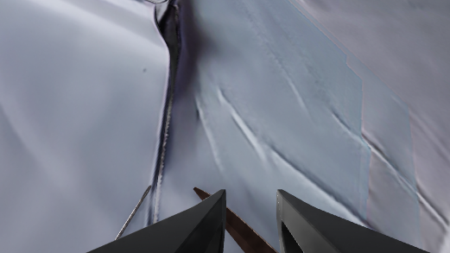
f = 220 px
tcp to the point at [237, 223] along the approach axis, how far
about 0.073 m
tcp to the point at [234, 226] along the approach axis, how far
about 0.072 m
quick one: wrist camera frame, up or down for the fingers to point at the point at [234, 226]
down
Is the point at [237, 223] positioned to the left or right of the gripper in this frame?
left
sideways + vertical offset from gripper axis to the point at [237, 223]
left by 0.011 m, down by 0.069 m
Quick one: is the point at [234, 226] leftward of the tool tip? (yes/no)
yes
